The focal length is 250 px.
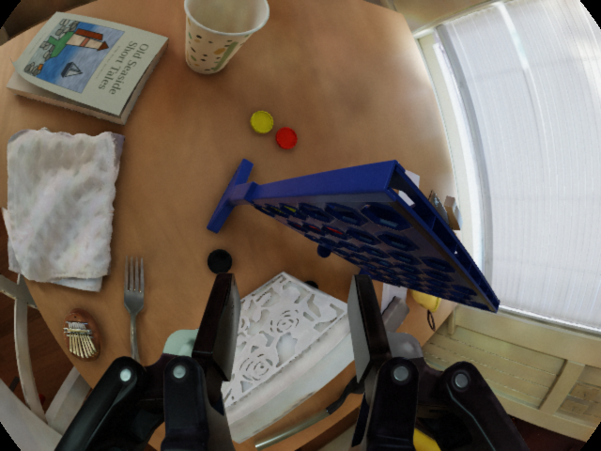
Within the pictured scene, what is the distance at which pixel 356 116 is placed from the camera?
1.292 ft

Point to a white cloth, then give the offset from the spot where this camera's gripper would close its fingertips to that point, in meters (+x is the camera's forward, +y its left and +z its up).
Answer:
[37,215], offset (0.053, 0.276, 0.036)

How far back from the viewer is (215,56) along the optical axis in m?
0.220

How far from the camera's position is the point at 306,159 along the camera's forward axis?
0.351 meters

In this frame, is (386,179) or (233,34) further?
(233,34)

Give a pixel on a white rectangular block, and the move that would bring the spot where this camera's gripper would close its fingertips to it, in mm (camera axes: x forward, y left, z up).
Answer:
(300, 334), offset (113, -3, -75)

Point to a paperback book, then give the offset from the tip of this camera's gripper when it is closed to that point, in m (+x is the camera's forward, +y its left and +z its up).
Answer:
(105, 54), offset (0.072, 0.223, 0.224)

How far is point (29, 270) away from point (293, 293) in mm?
323

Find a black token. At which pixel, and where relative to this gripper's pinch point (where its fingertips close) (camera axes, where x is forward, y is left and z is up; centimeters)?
(216, 262), offset (19.1, 10.1, -2.0)

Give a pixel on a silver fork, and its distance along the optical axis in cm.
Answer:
(133, 306), 24.1 cm

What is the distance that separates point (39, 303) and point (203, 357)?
1.060ft

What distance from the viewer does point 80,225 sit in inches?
7.60

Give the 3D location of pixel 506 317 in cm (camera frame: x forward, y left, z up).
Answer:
(56.4, -66.6, -29.6)

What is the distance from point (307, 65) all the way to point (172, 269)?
35.8 cm

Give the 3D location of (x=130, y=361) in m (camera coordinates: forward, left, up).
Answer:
(0.054, 0.051, -0.041)

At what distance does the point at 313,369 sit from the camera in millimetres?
181

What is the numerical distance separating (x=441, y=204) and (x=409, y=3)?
597 mm

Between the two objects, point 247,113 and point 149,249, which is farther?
point 247,113

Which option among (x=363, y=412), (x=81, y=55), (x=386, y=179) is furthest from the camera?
(x=81, y=55)

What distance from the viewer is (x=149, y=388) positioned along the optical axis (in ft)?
0.171

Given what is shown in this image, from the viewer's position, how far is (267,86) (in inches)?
12.22

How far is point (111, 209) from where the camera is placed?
0.695ft
